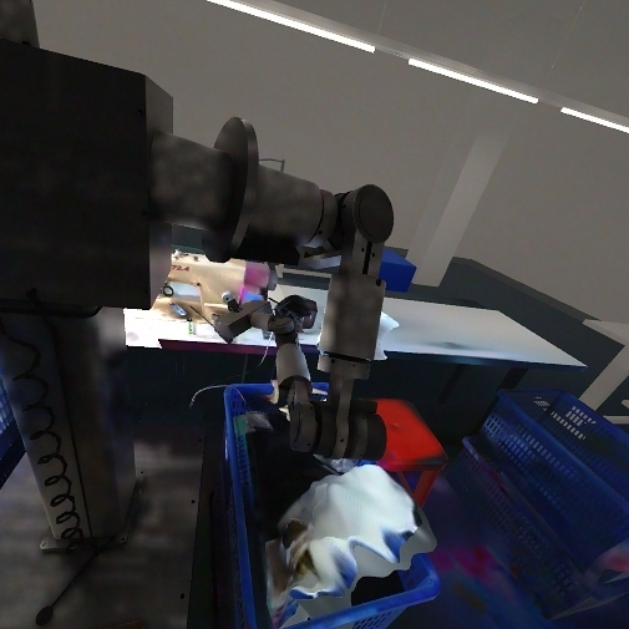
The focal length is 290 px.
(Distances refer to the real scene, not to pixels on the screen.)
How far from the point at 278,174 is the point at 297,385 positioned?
37.1cm

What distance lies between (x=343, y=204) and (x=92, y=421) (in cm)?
60.4

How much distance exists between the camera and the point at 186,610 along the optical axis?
625mm

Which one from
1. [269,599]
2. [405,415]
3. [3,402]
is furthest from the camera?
[405,415]

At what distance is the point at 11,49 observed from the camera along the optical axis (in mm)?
244

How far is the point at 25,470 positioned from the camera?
29.27 inches

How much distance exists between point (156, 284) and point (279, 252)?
0.683 feet

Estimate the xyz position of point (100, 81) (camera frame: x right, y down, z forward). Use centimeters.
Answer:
(-22.5, -24.5, 27.4)

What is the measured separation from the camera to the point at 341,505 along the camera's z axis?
2.344 ft

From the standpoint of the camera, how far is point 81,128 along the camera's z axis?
0.29 m

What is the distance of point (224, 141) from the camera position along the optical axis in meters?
0.44

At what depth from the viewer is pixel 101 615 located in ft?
1.89

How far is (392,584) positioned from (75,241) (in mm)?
948

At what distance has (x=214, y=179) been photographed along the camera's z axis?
38.2 centimetres

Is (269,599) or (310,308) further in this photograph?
(310,308)

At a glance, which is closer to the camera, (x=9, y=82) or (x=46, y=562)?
(x=9, y=82)

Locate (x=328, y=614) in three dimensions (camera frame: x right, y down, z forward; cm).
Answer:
(1.9, 55.2, 56.0)

